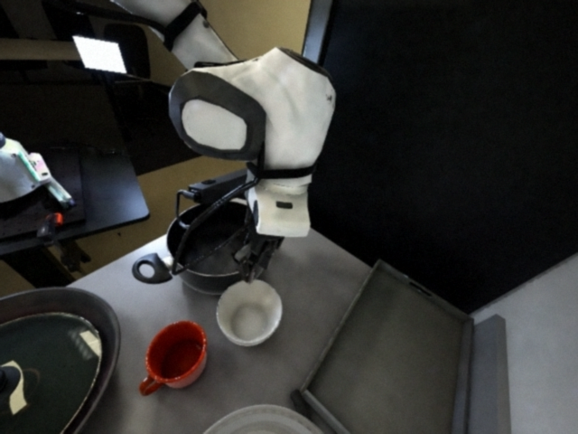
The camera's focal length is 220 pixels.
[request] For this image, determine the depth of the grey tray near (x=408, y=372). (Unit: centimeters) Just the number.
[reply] 46.7
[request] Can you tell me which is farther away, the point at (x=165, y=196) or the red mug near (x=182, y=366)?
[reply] point at (x=165, y=196)
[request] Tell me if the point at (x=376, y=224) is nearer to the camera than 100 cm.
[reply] Yes
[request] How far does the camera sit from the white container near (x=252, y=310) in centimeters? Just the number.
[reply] 50.6
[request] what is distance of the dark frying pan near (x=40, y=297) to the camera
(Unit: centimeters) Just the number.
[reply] 42.0
